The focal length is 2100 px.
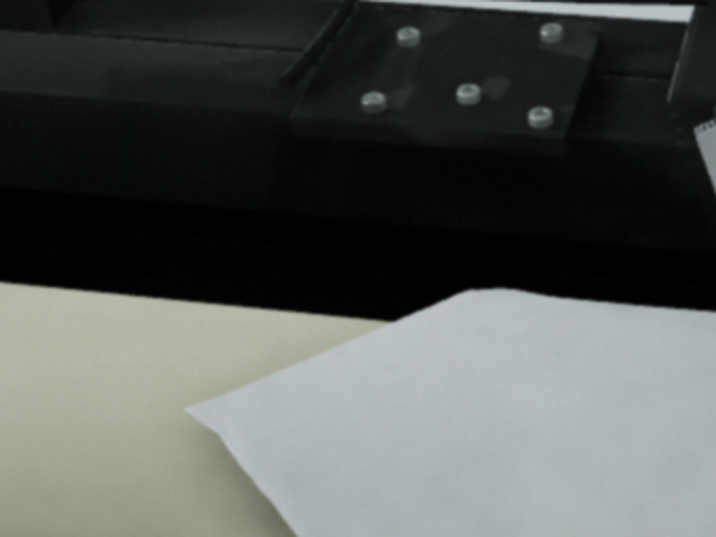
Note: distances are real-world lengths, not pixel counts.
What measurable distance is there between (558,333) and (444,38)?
0.634ft

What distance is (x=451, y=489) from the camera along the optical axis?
549 millimetres

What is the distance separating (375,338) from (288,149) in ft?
0.540

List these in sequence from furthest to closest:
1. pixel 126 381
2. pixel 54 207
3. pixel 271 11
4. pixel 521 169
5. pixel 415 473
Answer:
pixel 54 207
pixel 271 11
pixel 521 169
pixel 126 381
pixel 415 473

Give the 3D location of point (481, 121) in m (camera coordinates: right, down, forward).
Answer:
(0.041, -0.049, 0.704)

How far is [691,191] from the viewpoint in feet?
2.319

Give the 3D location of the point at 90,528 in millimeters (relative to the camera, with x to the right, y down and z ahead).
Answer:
(-72, 71, 572)

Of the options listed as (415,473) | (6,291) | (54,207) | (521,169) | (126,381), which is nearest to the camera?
(415,473)

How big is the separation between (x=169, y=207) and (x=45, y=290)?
0.692 ft

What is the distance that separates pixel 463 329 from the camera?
0.591 metres

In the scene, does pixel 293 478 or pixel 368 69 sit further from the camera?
pixel 368 69

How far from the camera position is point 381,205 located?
2.444 feet

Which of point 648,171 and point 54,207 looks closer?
point 648,171

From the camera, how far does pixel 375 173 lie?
0.737m

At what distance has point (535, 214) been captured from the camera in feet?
2.394

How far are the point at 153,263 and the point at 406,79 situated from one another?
179mm

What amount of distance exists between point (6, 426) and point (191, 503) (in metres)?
0.068

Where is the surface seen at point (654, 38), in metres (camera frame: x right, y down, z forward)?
(0.107, -0.083, 0.755)

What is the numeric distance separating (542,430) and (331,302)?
28.0 centimetres

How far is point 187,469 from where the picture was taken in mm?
589

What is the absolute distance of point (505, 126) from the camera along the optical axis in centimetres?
70.0

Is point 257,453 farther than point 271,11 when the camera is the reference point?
No

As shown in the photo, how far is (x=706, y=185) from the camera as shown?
704 mm
